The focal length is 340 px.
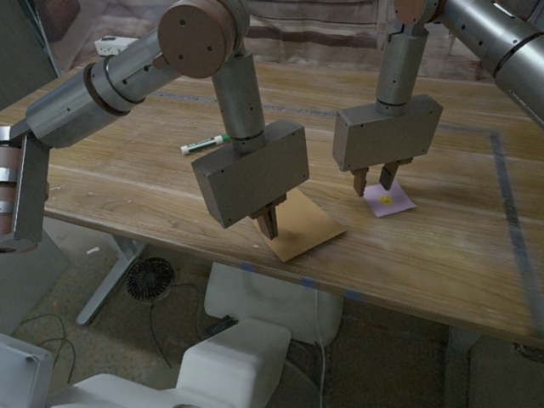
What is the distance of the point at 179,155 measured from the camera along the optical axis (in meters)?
0.747

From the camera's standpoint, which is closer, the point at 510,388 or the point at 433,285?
the point at 433,285

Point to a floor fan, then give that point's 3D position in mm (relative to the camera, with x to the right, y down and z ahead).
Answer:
(158, 286), at (-480, 351, 1418)

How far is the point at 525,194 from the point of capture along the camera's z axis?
60.9cm

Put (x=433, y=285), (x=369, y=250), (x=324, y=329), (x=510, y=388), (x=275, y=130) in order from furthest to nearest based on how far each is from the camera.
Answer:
1. (x=324, y=329)
2. (x=510, y=388)
3. (x=369, y=250)
4. (x=433, y=285)
5. (x=275, y=130)

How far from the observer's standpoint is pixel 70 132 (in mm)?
361

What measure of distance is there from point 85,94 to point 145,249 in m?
1.457

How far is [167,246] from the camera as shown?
0.585 meters

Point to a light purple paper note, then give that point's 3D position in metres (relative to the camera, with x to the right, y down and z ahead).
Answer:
[400,200], at (0.235, -0.007, 0.612)

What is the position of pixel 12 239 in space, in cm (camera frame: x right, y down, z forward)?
(-27.0, 3.7, 34.8)

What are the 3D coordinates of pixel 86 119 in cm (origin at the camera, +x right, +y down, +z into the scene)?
(-19.2, -8.7, 34.6)

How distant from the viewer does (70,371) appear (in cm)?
127.7

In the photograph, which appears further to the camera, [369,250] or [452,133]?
[452,133]

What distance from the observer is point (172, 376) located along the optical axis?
49.02 inches

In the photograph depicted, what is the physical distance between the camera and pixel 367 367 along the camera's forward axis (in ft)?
4.043

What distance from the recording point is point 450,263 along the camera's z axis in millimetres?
514

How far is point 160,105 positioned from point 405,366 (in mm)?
1215

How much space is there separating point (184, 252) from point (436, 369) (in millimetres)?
1109

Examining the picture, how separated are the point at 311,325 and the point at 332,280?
2.924 ft
